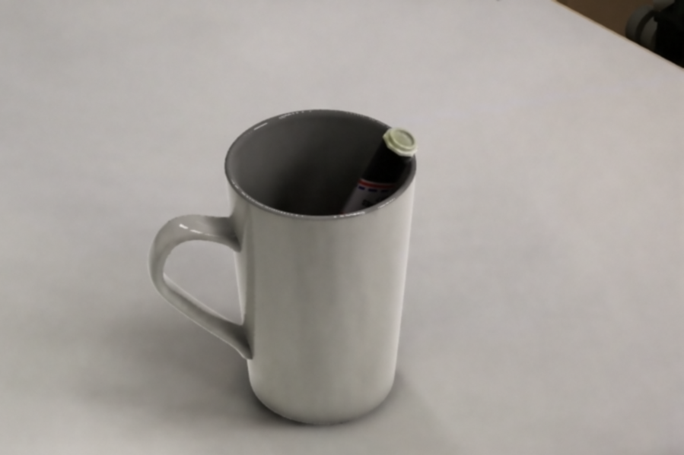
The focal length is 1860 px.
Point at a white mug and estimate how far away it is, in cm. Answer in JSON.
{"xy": [310, 298], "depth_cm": 81.6}
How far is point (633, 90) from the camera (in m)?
1.088
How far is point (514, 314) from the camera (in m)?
0.933
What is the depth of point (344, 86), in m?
1.096
